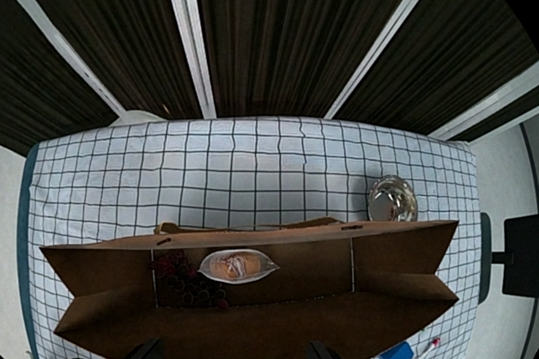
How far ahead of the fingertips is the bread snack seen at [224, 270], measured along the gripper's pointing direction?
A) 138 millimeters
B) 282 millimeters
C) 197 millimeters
C
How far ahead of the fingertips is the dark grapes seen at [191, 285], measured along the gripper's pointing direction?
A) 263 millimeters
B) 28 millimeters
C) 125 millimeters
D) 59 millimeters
A
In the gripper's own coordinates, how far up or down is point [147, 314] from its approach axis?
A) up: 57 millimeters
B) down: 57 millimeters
B
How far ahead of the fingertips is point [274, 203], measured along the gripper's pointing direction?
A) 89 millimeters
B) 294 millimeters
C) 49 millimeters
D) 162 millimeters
B
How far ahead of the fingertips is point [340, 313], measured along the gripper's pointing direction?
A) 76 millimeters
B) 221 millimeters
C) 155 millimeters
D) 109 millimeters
C
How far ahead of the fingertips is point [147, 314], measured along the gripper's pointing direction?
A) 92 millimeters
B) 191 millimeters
B
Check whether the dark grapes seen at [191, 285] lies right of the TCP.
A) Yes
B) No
B
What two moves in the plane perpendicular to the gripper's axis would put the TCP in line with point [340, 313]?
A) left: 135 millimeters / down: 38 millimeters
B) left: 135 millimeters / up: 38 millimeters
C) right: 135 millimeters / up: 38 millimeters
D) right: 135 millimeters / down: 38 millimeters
D
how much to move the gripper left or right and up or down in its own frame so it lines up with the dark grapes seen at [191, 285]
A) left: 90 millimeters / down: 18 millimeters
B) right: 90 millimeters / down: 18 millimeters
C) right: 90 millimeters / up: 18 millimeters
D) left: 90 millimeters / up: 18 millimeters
A
